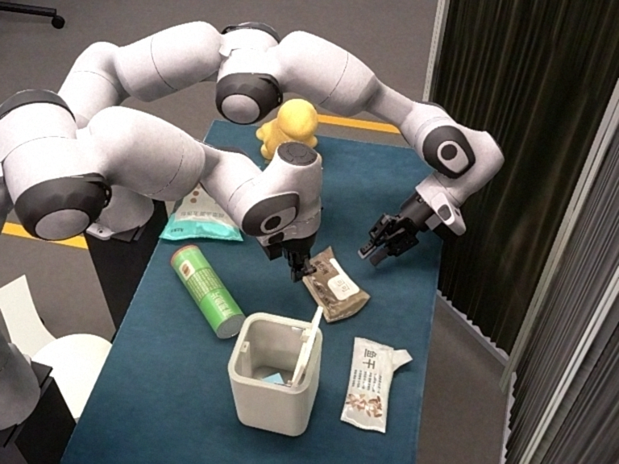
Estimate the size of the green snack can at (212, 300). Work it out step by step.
Physical span ≈ 21.0 cm
Edge pixels: (180, 252), (236, 334)
Span in the image = √((236 − 180)² + (334 − 252)²) = 99 px
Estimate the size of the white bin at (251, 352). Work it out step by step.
Physical span ≈ 21.1 cm
Edge pixels: (268, 430), (278, 315)
Span in the image = √((278 − 268)² + (430 − 315)²) = 115 px
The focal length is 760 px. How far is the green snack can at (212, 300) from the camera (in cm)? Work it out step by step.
Depth = focal length × physical span ÷ span in the image = 760 × 21.0 ÷ 99 = 161.2 cm
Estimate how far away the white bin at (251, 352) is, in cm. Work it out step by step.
Depth = focal length × physical span ÷ span in the image = 760 × 21.1 ÷ 115 = 139.4 cm
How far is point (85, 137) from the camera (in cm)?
100.6
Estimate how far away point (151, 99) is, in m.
1.42
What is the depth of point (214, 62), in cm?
135.1
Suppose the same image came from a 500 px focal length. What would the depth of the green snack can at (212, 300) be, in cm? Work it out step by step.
Depth = focal length × physical span ÷ span in the image = 500 × 21.0 ÷ 99 = 106.1 cm
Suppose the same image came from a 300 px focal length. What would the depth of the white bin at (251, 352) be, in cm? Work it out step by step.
Depth = focal length × physical span ÷ span in the image = 300 × 21.1 ÷ 115 = 55.0 cm
